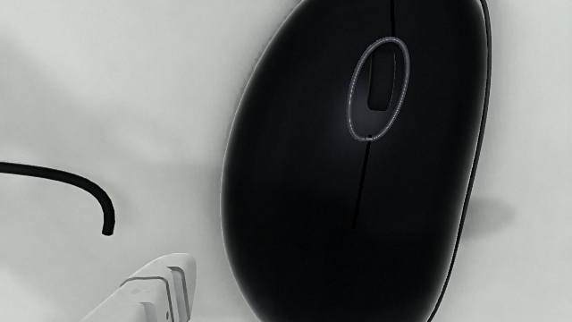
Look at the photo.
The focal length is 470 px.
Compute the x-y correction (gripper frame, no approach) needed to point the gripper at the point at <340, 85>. 1.6 cm right, 2.9 cm up.
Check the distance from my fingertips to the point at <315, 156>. Approximately 3.0 cm.
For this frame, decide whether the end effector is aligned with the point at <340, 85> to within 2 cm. No.
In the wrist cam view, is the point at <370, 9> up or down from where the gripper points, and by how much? 4.5 cm up.
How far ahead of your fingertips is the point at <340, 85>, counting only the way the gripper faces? Approximately 2.9 cm.
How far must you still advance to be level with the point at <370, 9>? Approximately 3.4 cm.
